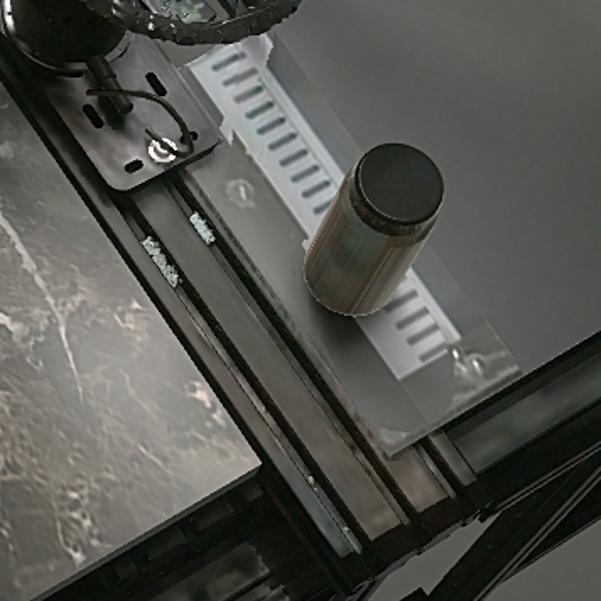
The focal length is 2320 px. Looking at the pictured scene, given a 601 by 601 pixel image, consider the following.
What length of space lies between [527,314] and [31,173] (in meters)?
0.273

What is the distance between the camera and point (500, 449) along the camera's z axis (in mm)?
1203

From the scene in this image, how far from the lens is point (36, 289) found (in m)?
1.184

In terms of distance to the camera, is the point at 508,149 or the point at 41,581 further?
the point at 508,149

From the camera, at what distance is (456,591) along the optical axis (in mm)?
1786

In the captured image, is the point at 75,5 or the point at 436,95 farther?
the point at 436,95

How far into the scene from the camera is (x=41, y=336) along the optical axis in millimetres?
1174

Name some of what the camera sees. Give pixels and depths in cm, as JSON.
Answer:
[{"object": "jar", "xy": [373, 249], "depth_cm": 114.1}]

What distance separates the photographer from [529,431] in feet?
3.975

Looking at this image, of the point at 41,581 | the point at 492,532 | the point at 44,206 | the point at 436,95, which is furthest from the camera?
the point at 492,532

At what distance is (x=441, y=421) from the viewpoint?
1199 millimetres

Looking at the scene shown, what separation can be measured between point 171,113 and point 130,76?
7.3cm

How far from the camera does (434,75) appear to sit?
1.288 m

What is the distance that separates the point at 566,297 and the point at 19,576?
335mm

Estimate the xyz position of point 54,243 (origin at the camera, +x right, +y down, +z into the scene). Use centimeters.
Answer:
(-12.6, -2.9, 119.7)

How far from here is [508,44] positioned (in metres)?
1.308

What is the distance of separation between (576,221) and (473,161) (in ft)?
0.215

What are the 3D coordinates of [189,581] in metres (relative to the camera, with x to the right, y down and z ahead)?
(-0.057, 0.145, 1.190)
